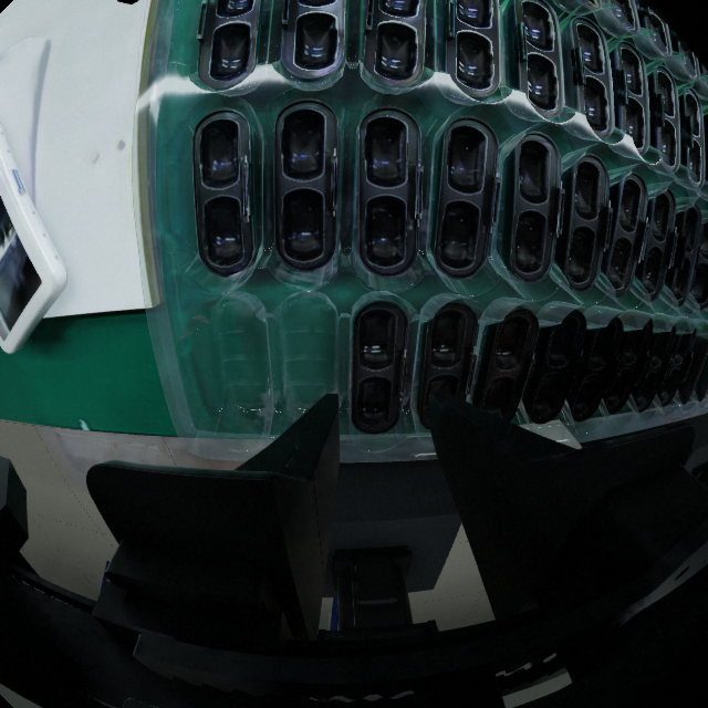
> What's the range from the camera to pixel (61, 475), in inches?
Somewhere near 47.7 inches.
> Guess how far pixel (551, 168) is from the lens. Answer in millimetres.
Somewhere near 112 millimetres.
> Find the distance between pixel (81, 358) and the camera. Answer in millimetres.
The camera is 154 millimetres from pixel (81, 358).
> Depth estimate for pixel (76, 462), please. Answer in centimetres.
Pixel (76, 462) sits about 117.2 centimetres away.
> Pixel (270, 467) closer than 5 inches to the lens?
Yes.
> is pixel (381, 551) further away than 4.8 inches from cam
Yes.
